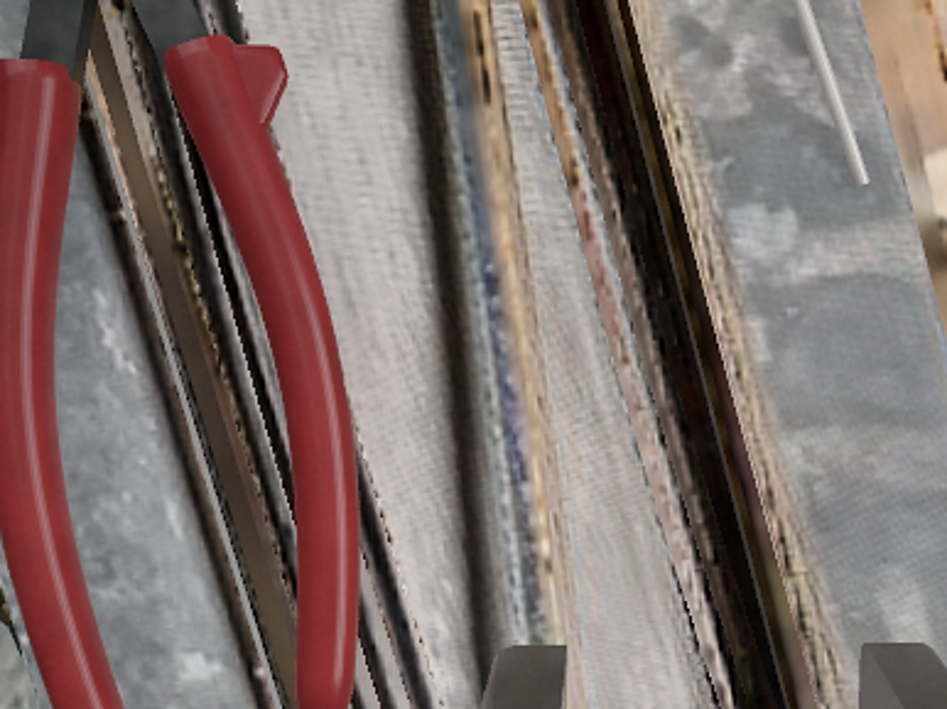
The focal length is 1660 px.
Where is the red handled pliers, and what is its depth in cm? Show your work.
Pixel: (15, 317)
Opposite edges: (26, 27), (50, 703)
Span in the image = sqrt((50 - 26)^2 + (703 - 27)^2) = 676 px
Real span: about 11.7 cm
Depth = focal length * real span / span in the image = 1660 * 11.7 / 676 = 28.7 cm
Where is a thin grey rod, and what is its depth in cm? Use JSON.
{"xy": [820, 67], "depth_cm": 29.8}
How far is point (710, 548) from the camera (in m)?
0.306
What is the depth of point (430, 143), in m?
0.292
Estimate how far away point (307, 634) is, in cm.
29.0
